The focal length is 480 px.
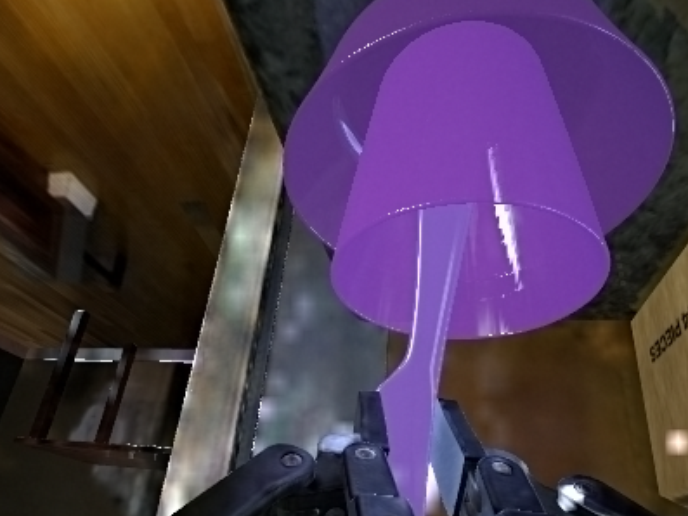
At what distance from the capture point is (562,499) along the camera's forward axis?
110 millimetres

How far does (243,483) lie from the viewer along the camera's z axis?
0.096 m

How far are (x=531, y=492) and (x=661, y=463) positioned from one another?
0.214 meters

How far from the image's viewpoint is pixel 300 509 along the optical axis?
0.105 m

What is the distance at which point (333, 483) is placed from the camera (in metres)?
0.109

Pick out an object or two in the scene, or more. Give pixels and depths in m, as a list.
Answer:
- purple cup (425, 149): 0.127 m

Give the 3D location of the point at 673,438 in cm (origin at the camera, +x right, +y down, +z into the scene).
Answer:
(17.3, 9.8, 25.0)

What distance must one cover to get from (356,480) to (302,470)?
0.49 inches

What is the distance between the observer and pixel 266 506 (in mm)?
95

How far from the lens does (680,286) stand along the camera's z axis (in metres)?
0.255

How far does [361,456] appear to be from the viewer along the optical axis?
113mm

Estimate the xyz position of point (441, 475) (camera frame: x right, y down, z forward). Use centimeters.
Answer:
(3.0, 6.8, 14.2)

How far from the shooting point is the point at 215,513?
86 millimetres
